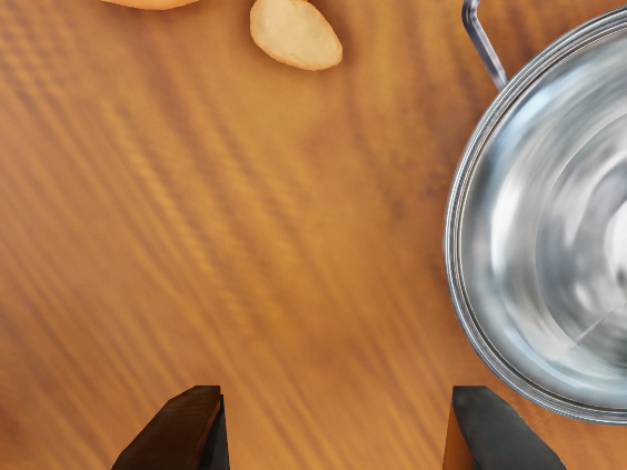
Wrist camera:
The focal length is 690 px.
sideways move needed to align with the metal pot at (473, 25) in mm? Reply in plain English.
My estimate is 29 mm to the right.

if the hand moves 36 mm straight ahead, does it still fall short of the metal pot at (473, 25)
No

